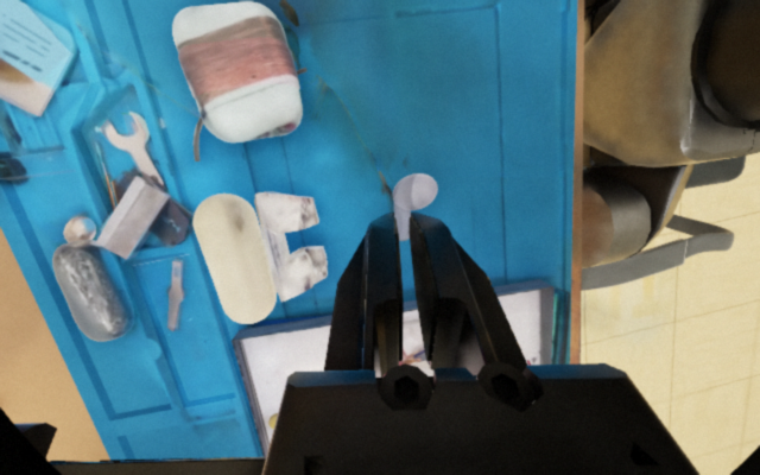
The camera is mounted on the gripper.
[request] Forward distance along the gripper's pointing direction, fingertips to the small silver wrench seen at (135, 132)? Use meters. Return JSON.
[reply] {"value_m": 0.046}
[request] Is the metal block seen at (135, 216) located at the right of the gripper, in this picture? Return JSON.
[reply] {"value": false}
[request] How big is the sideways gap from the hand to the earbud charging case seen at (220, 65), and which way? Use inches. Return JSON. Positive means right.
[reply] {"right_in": -2.8}
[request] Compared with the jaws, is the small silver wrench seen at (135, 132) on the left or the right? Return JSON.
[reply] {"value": "left"}
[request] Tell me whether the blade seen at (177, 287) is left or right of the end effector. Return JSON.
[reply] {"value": "left"}
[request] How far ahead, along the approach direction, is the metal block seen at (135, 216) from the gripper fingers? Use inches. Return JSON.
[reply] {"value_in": 0.9}
